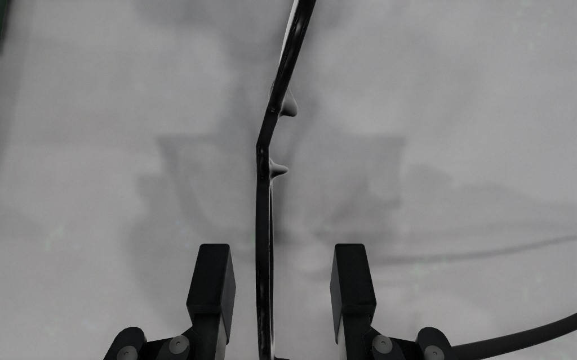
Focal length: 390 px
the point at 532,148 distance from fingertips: 11cm
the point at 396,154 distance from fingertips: 7cm
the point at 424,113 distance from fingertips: 8cm
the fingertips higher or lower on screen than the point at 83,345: higher
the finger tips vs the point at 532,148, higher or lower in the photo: lower
